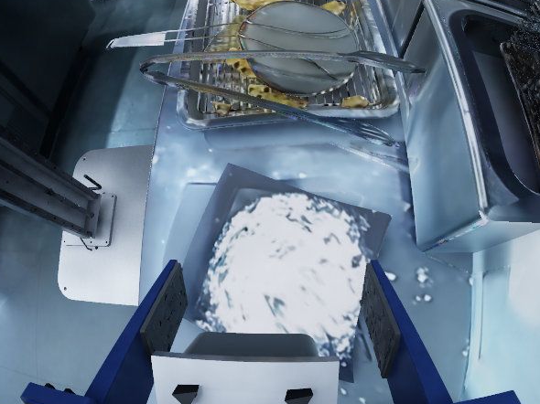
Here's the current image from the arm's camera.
Depth-wise, along the approach, the gray skimmer at pixel x=328, y=36 lies in front of the fingers by 0.342 metres.
The lateral and vertical move bringing the gripper in line with the gray skimmer at pixel x=328, y=36 is 0.065 metres right and 0.169 metres up.
Measured from the camera, the surface at x=424, y=132 is 0.339 metres away.
For the fingertips to be even with the surface at x=239, y=33, the arm must advance 0.309 metres.
To line the gripper up with the surface at x=424, y=132 in its own frame, it must move 0.050 metres up.
Moving straight along its axis, the tool tip reaches the level of the surface at x=312, y=225 after 0.198 metres.
